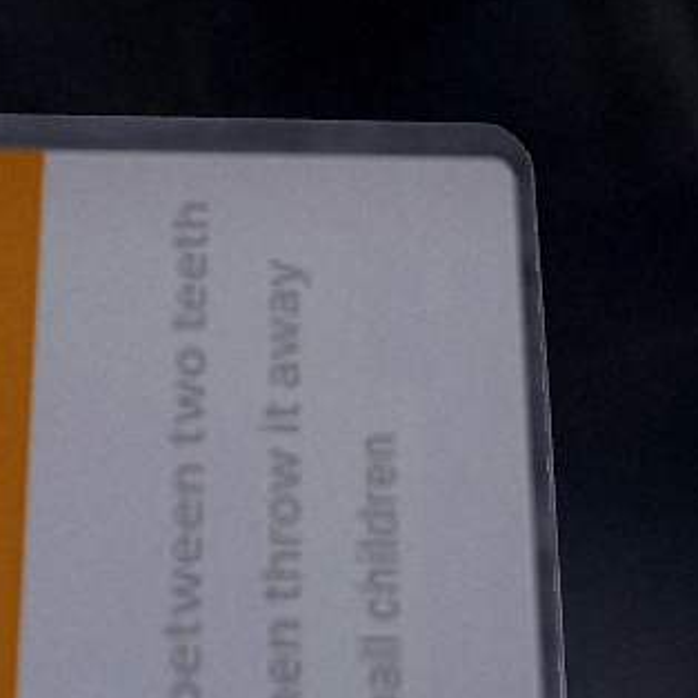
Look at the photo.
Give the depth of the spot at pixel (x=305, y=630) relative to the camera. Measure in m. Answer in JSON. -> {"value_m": 0.07}
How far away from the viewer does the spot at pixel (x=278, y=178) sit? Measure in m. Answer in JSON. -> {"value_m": 0.08}
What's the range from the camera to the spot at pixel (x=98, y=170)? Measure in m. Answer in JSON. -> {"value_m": 0.08}
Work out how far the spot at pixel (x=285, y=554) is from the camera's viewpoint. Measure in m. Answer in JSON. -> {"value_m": 0.08}
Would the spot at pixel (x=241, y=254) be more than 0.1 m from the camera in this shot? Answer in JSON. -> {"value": false}
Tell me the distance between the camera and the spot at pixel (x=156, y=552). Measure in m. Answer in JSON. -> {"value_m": 0.08}
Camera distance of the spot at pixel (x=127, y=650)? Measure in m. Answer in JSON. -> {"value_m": 0.07}
